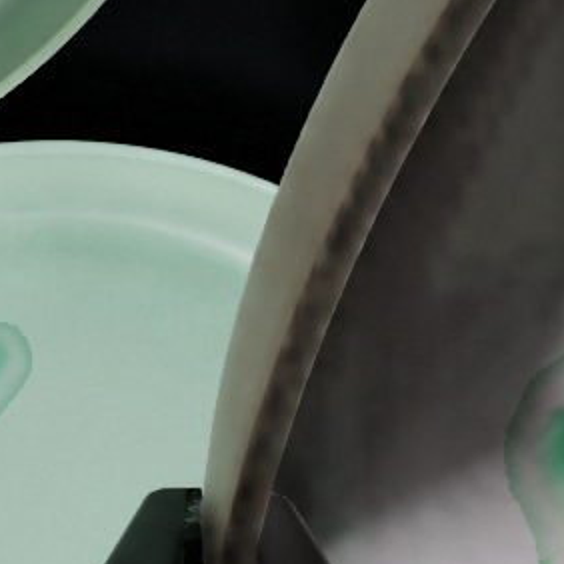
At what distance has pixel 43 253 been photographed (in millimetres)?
205

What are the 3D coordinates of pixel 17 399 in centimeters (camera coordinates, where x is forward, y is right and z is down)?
(20.6, -4.5, 2.0)

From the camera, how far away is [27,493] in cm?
20.7

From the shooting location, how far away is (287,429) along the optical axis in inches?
2.73

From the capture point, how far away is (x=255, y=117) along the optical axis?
0.699 ft

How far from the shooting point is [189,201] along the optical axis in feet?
0.672

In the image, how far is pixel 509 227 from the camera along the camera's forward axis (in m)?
0.096

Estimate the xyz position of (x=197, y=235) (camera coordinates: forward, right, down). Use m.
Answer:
(0.212, -0.015, -0.008)

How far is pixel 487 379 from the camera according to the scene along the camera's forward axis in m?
0.103

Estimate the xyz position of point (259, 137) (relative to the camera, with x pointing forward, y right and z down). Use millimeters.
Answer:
(214, -4, -26)

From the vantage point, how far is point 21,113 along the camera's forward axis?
20.1 centimetres

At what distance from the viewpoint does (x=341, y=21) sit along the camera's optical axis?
213 mm
